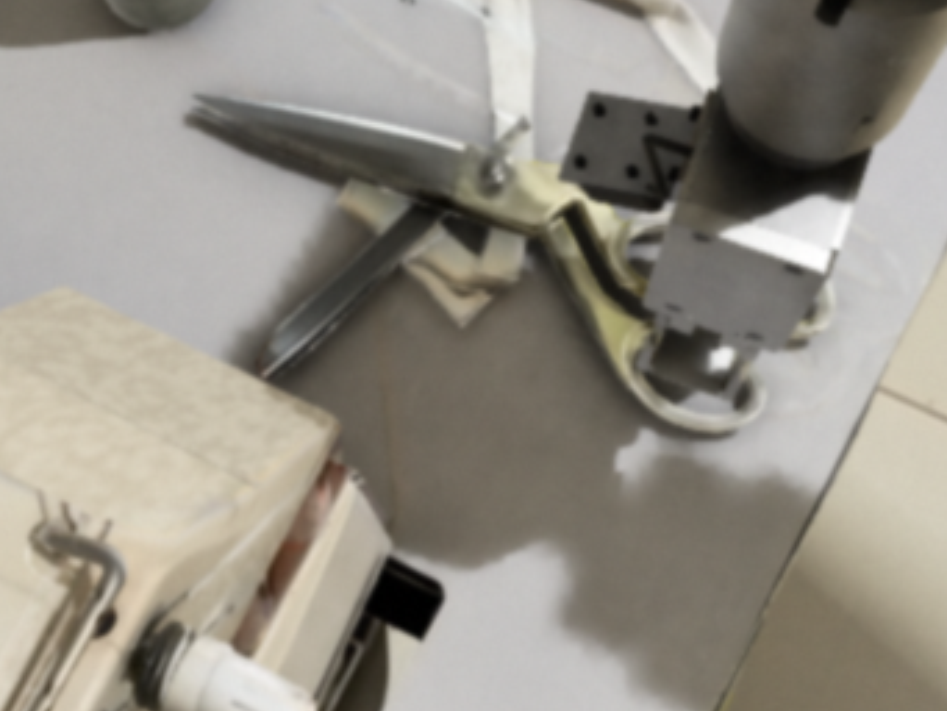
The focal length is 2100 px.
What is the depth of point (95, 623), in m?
0.49
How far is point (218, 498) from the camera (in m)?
0.55
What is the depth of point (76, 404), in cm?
56.9
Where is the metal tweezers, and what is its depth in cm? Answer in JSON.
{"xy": [381, 251], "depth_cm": 74.3}
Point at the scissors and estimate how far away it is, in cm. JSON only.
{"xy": [354, 145], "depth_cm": 74.0}
